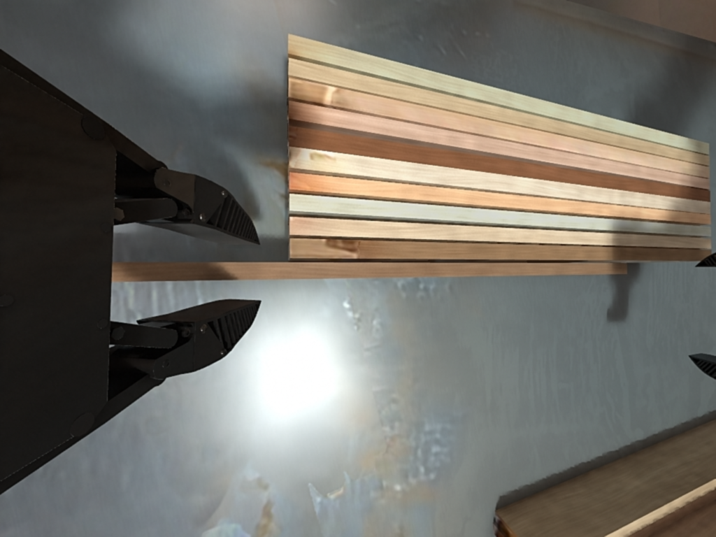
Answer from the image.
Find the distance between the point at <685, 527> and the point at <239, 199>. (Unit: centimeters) Approx. 60.4 centimeters.
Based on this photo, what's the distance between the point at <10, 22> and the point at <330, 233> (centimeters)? Approx. 28.6 centimeters.
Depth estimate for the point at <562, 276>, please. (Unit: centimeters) Approx. 34.3 centimeters.
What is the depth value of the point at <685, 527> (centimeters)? Approx. 29.7 centimeters.
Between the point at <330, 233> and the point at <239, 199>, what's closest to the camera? The point at <330, 233>.
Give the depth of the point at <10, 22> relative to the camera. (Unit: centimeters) Approx. 19.3 centimeters.
